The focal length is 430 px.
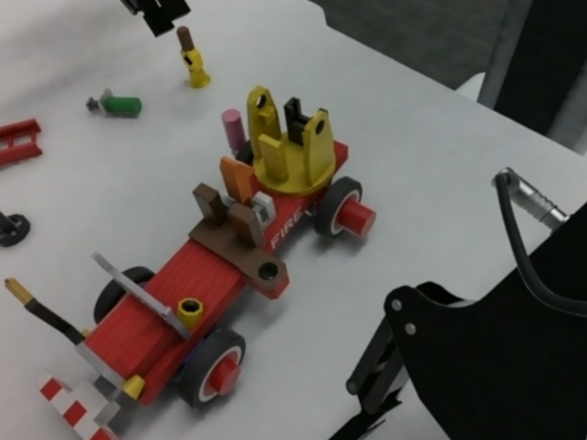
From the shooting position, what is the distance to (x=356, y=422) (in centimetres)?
18.0

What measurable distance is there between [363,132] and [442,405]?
273 millimetres

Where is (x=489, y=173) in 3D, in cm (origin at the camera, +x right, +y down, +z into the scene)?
(15.7, -3.8, 34.7)

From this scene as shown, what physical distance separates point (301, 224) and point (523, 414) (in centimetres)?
21.9

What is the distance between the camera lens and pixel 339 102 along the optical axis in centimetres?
41.1

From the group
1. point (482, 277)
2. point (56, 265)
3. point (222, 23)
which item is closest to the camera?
point (482, 277)

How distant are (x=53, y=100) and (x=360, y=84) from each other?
333 millimetres

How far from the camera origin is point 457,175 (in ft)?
1.14

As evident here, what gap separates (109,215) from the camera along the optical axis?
14.25 inches

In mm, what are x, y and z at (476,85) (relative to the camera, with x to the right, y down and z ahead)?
(442, -326, 1030)

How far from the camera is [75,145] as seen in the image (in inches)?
16.34

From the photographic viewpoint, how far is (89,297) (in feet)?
1.05

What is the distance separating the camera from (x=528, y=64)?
2.016ft

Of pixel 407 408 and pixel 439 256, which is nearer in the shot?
pixel 407 408

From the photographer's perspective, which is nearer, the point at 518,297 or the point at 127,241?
the point at 518,297

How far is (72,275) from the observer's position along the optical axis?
33.2cm

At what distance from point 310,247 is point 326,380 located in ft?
0.32
